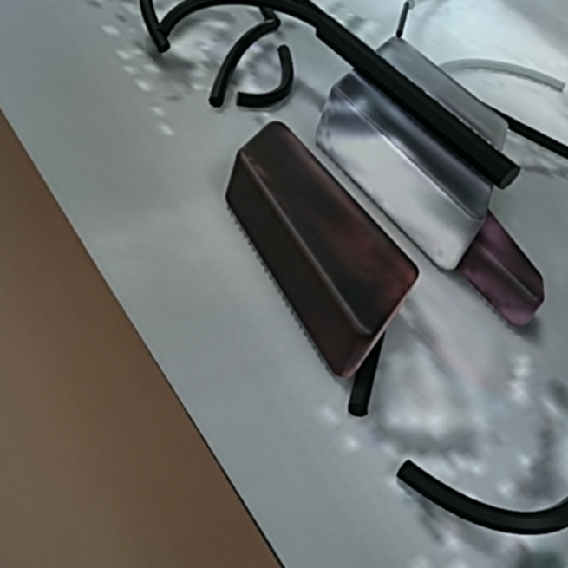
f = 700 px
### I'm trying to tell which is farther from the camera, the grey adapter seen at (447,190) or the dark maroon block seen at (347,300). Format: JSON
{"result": "grey adapter"}

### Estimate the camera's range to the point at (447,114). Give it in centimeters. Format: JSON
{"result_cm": 24.0}

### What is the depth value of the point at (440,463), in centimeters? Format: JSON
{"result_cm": 17.6}

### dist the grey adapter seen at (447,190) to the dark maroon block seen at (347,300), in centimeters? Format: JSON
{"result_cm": 6.6}

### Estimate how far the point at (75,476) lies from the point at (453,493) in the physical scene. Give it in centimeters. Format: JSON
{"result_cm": 8.5}

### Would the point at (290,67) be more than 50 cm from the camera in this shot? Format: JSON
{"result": false}

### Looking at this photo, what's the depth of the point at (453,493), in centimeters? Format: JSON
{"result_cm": 16.0}

